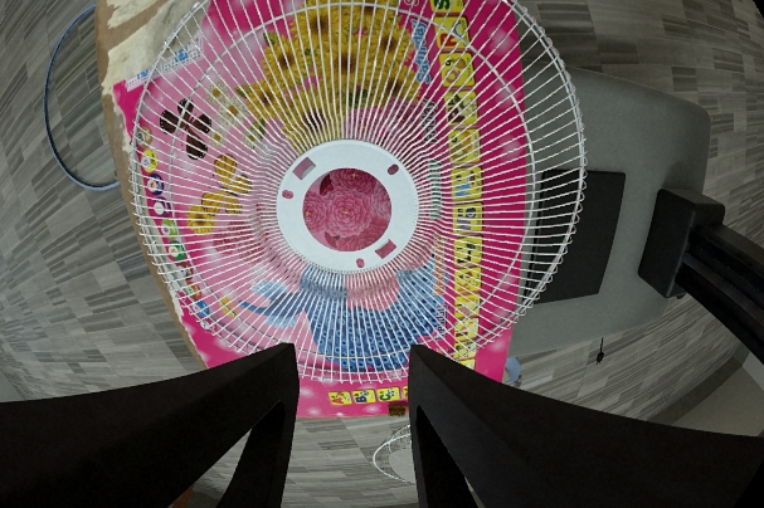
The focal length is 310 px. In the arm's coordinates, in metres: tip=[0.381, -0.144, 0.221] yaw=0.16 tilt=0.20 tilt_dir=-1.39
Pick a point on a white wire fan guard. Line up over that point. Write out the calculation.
White wire fan guard: at (327, 150)
Where the gripper would land: (363, 177)
Offset right in the picture ≈ -0.020 m
Offset up in the picture ≈ 0.032 m
Picture right, in the arm's axes = (cos(yaw), sin(yaw)) = (cos(0.16), sin(0.16)) = (0.987, 0.159)
Picture up, in the arm's axes = (-sin(yaw), cos(yaw)) = (-0.159, 0.987)
Move = offset right * picture right + offset up * picture up = -0.020 * (0.987, 0.159) + 0.032 * (-0.159, 0.987) = (-0.025, 0.028) m
Target = tip + move = (0.381, -0.144) + (-0.025, 0.028) = (0.356, -0.116) m
Length of the move = sqrt((-0.025)^2 + 0.028^2) = 0.038 m
Lined up before the move (within 0.02 m)? 0.038 >= 0.02, so no
